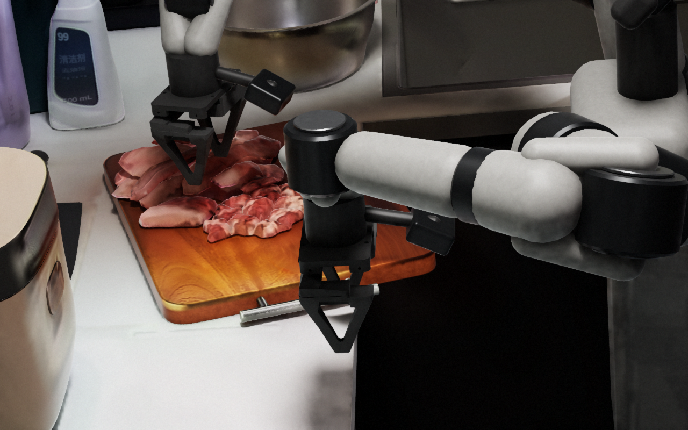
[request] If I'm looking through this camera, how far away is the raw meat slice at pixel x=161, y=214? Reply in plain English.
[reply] It's about 2.58 m away.
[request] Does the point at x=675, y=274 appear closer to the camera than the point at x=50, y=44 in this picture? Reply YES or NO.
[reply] YES
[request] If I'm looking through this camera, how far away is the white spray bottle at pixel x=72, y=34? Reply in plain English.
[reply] That's 2.84 m.
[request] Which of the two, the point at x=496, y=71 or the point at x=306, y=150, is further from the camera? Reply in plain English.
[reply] The point at x=496, y=71 is deeper.
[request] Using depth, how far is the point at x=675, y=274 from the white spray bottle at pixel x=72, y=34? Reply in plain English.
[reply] approx 0.90 m
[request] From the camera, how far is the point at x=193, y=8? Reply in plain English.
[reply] 2.48 m.
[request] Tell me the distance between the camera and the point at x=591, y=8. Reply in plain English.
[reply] It's 2.40 m away.
